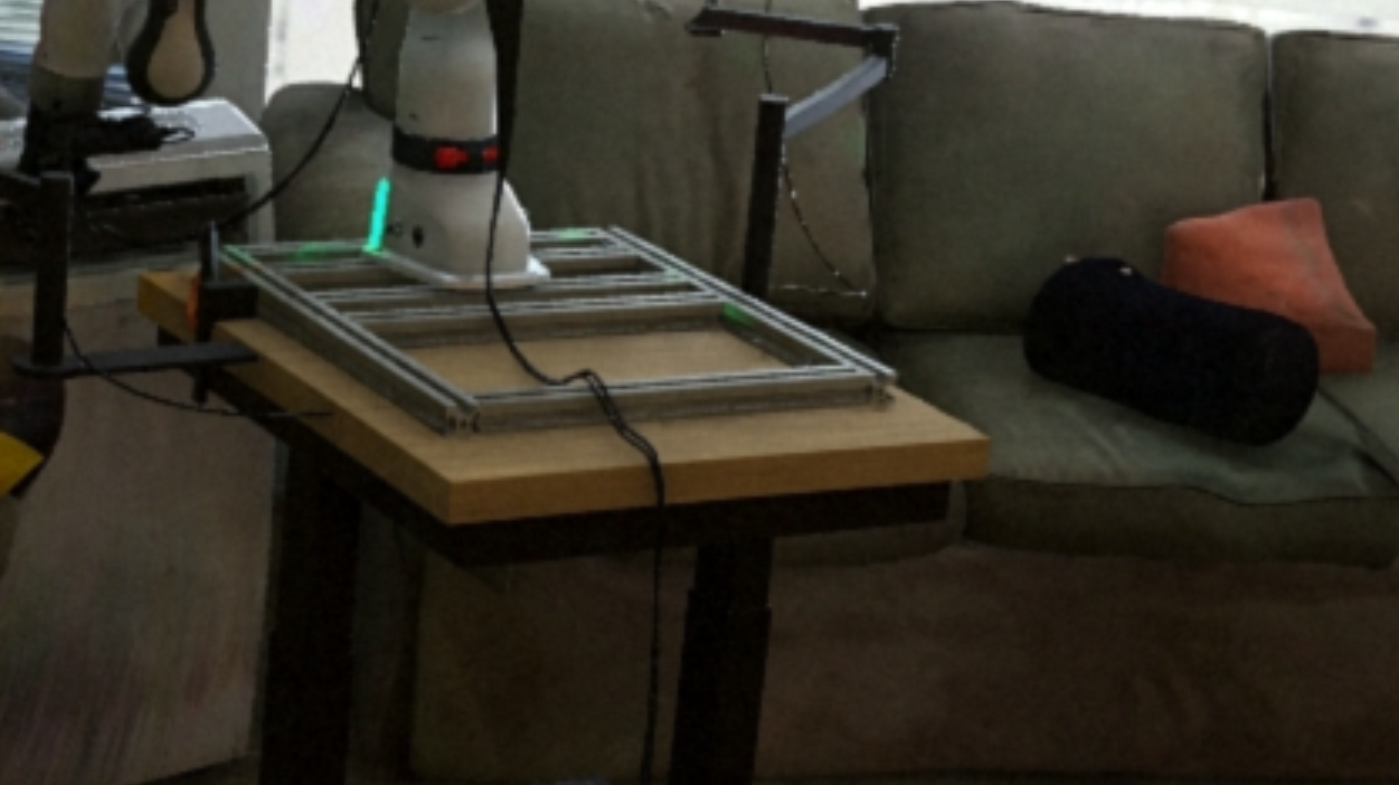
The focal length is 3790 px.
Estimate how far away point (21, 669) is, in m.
4.49
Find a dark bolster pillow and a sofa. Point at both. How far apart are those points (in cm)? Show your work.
Dark bolster pillow: at (1232, 363), depth ≈ 501.4 cm
Sofa: at (1142, 692), depth ≈ 500.9 cm
Gap in the image plane ≈ 45.1 cm
Depth gap = 501.4 - 500.9 = 0.5 cm
Straight-line distance = √(gap in the image plane² + depth gap²) = √(45.1² + 0.5²) = 45.1 cm
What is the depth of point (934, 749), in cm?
498.3
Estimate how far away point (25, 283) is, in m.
4.38
